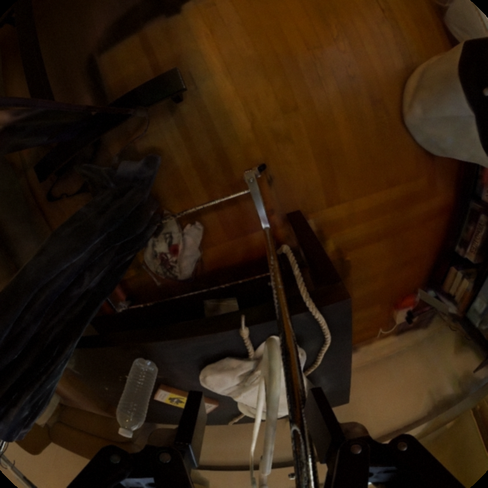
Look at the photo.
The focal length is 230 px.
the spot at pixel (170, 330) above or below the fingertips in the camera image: Above
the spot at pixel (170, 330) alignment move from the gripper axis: 16 cm left and 15 cm down
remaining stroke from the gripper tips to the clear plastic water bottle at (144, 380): 27 cm
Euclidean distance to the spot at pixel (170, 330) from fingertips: 40 cm
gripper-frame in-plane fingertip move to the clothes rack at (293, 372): 6 cm right and 11 cm down
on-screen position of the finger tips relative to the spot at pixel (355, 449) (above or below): Above
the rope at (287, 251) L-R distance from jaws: 8 cm right
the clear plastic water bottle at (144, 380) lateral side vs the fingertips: Left
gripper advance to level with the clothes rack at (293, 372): 15 cm
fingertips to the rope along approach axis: 36 cm
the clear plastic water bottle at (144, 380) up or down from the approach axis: Down
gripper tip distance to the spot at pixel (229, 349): 35 cm
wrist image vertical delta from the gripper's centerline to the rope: 1 cm up
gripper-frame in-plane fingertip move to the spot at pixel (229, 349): 4 cm left and 18 cm down
